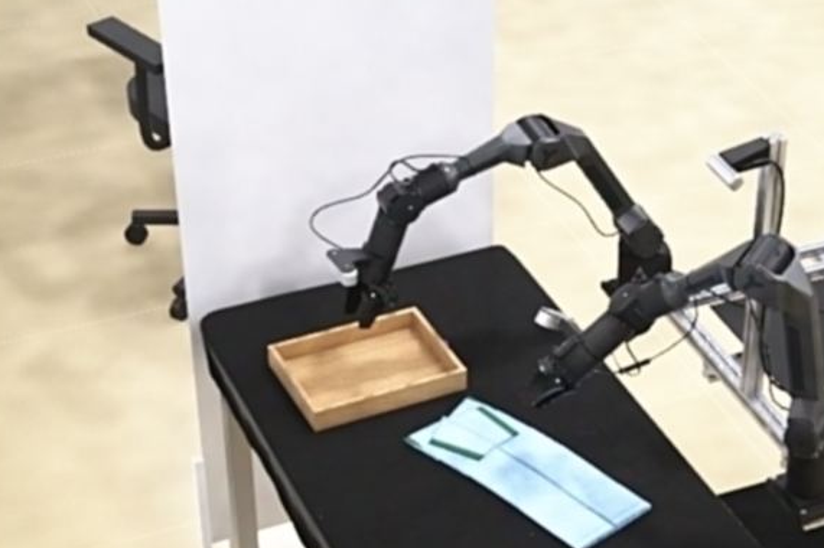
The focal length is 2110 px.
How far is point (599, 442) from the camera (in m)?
3.46
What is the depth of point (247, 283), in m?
3.78
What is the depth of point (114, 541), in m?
4.35
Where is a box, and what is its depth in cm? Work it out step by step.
Pixel: (361, 385)
Opposite edges: (287, 390), (448, 345)
Span in the image = sqrt((448 - 287)^2 + (390 - 345)^2) = 167 px
True span ≈ 28.7 cm
Depth = focal length * true span / span in the image = 2110 * 28.7 / 167 = 362.6 cm
